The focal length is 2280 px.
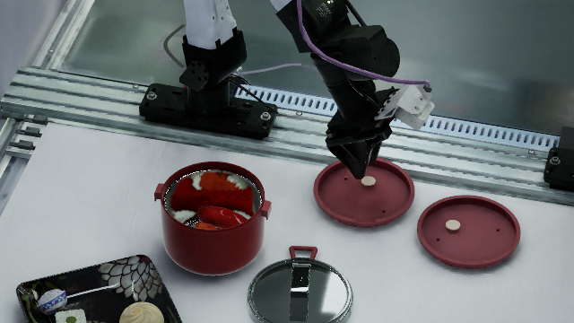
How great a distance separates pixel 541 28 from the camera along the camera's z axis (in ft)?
11.799

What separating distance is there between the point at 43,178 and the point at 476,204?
63.1 cm

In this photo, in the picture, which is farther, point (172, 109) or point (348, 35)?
point (172, 109)

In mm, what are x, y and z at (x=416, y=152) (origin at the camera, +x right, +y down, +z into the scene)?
(192, -14, 3374)

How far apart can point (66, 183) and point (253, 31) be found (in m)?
0.448

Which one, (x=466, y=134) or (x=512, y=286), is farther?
(x=466, y=134)

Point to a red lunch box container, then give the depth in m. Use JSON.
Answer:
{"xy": [180, 231], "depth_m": 3.110}

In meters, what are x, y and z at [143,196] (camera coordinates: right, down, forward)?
(-0.208, 0.050, 3.290)

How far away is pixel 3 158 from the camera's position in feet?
11.126

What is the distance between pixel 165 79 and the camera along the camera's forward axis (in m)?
3.487

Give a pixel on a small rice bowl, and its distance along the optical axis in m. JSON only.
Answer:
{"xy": [56, 299], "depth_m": 3.069}

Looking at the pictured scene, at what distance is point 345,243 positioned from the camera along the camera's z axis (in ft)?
10.550

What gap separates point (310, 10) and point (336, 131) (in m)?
0.197

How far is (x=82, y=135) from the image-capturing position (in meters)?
3.392

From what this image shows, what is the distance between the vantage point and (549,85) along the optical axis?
11.434 ft

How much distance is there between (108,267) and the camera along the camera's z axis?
123.76 inches

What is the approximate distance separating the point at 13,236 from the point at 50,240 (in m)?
0.055

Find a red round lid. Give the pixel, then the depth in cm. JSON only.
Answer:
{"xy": [384, 205], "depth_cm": 327.5}

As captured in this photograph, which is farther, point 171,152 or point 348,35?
point 171,152

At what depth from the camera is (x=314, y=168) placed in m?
3.339
